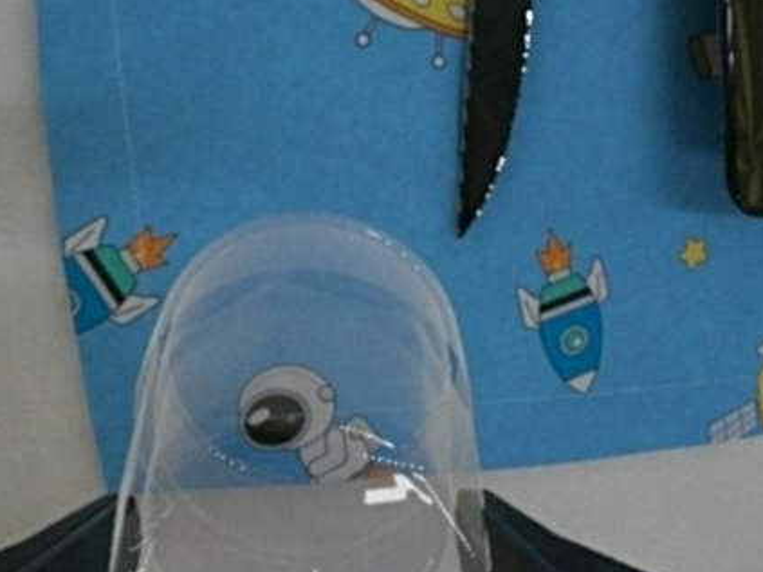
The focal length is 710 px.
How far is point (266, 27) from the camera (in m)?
0.179
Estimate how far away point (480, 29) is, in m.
0.183
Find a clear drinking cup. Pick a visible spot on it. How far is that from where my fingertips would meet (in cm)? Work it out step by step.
Where the fingertips would meet: at (296, 484), depth ≈ 13.9 cm
Clear drinking cup: at (275, 379), depth ≈ 10.8 cm
Ahead = object depth - fingertip depth = 10.8 - 13.9 = -3.1 cm
Right of the fingertips ≈ 0.0 cm
Down from the fingertips ≈ -2.2 cm
Distance = sqrt(ahead^2 + right^2 + down^2) = sqrt((-3.1)^2 + 0.0^2 + (-2.2)^2) = 3.8 cm
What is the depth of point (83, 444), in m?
0.231
